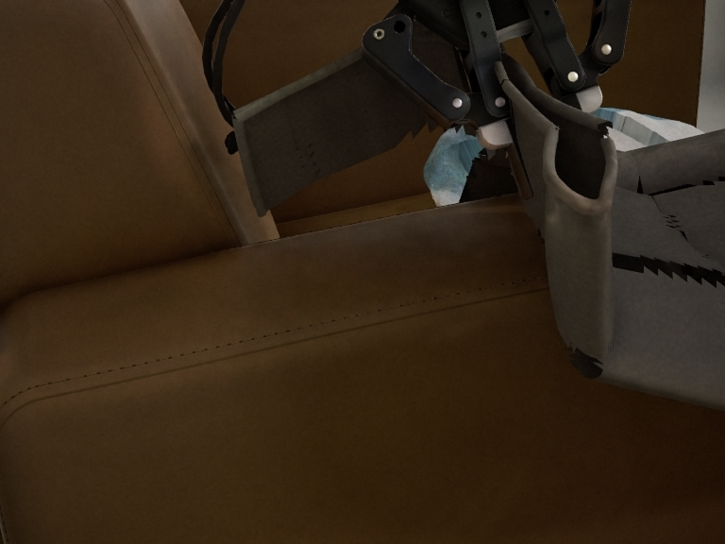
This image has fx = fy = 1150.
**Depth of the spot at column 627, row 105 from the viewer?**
Approximately 127.9 cm

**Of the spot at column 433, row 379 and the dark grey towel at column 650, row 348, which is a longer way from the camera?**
The spot at column 433, row 379

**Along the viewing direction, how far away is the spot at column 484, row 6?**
Approximately 51.9 cm

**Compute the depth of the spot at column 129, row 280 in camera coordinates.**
Approximately 59.5 cm

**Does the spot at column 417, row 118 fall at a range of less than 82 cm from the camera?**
Yes

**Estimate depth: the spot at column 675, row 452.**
Approximately 61.9 cm

